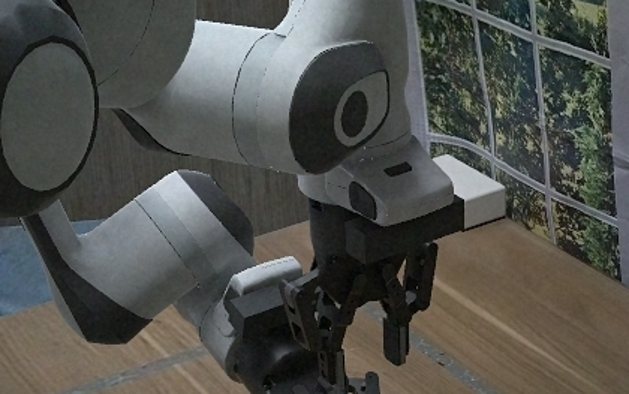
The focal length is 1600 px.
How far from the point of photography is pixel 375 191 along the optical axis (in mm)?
1144

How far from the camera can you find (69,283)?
1.382 metres

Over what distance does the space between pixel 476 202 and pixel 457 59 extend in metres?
0.191

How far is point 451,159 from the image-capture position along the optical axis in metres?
2.136

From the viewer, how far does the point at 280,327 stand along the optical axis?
1.421m

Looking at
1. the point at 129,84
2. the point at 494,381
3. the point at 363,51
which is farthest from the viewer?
the point at 494,381

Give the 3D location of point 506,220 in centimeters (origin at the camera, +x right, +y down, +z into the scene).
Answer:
(24.9, 3.1, 206.2)

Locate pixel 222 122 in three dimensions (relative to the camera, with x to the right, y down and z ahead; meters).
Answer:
(-0.063, -0.051, 1.087)

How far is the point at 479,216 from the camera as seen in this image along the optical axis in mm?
2044

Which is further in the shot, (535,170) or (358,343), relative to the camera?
(535,170)

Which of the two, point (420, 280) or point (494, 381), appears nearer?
point (420, 280)

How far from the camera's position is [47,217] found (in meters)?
1.363

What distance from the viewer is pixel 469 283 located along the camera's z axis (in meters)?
1.916

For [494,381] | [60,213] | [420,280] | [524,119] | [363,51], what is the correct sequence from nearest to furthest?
[363,51]
[420,280]
[60,213]
[494,381]
[524,119]

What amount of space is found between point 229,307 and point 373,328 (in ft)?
1.547

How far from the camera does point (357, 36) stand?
3.640 feet

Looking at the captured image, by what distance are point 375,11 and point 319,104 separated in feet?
0.328

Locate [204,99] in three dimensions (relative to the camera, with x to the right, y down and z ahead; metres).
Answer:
(-0.075, -0.066, 1.089)

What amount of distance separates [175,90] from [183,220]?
0.314m

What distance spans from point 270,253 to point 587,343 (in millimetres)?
446

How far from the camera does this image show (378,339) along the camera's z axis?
5.944ft

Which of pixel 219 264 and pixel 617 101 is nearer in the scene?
pixel 219 264

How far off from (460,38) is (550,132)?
20.4 centimetres
